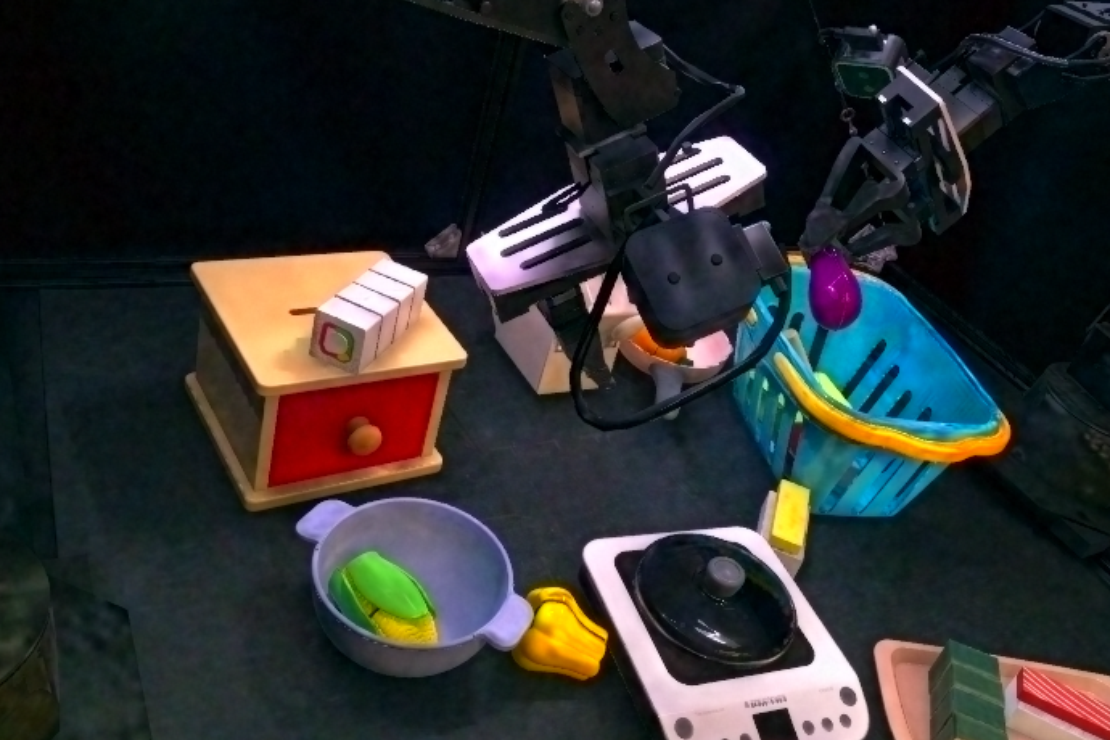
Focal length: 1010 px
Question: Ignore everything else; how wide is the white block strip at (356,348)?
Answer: The white block strip at (356,348): about 4.3 centimeters.

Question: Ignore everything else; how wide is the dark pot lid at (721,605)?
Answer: The dark pot lid at (721,605): about 11.6 centimeters.

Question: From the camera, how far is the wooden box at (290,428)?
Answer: That's 67.2 centimeters.

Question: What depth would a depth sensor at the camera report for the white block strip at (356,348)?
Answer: It's roughly 65.0 centimeters from the lens.

